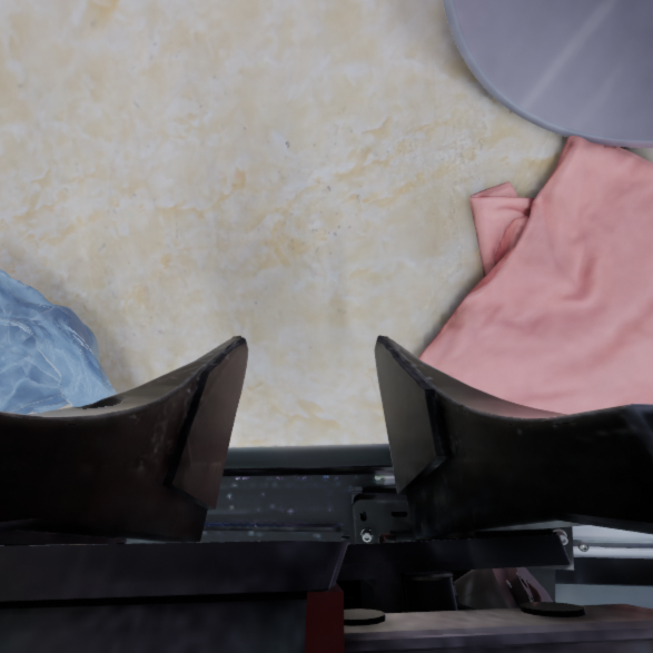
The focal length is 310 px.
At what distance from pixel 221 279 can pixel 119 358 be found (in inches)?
6.01

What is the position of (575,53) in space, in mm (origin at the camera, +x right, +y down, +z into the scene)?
(202, -221, 244)

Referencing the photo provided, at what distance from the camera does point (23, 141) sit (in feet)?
1.066

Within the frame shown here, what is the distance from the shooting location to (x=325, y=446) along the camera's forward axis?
12.96 inches

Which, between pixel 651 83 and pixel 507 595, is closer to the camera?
pixel 507 595

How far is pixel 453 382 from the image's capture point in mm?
90

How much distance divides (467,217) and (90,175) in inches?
15.03

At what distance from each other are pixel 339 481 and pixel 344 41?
425mm

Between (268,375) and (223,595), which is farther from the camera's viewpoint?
(268,375)

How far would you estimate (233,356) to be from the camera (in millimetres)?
123

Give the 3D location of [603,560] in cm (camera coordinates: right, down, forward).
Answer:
(32.6, 27.5, 35.6)

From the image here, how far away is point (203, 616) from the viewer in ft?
0.073

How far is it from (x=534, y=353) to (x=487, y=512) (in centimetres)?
24.5

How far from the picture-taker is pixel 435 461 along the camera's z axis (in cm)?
8.1

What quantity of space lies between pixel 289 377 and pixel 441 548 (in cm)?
26.4

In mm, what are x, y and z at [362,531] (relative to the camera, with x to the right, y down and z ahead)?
(36, 203, 304)

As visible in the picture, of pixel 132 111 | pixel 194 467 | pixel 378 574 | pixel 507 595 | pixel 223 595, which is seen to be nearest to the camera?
pixel 223 595

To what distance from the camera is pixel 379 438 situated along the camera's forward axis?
0.319 m

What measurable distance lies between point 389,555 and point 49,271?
1.435ft

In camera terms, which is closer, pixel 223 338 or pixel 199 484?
pixel 199 484

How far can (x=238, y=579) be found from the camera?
0.88 inches

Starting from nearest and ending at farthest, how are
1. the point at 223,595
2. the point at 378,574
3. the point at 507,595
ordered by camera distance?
the point at 223,595
the point at 378,574
the point at 507,595

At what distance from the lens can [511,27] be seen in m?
0.235
